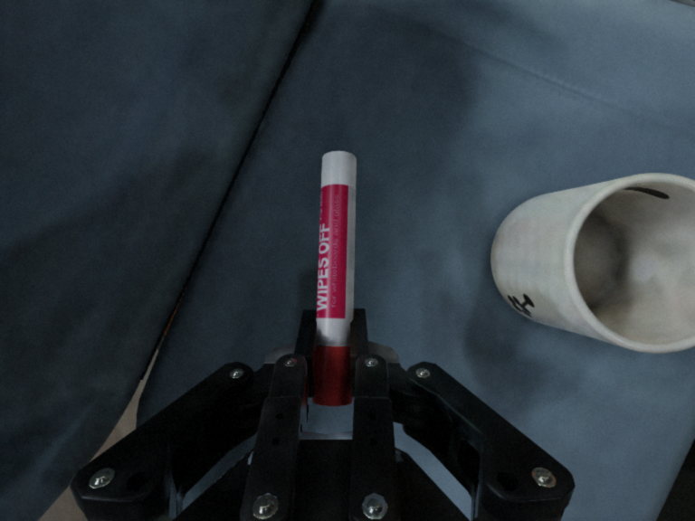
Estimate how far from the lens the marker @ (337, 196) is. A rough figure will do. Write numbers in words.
Eighteen centimetres.

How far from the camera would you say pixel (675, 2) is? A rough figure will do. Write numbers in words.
Twenty-four centimetres.

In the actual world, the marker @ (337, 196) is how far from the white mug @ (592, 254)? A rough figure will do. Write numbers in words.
Twenty-one centimetres.

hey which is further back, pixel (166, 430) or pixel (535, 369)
Pixel (535, 369).

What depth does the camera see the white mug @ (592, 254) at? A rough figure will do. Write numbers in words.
Twenty-eight centimetres.

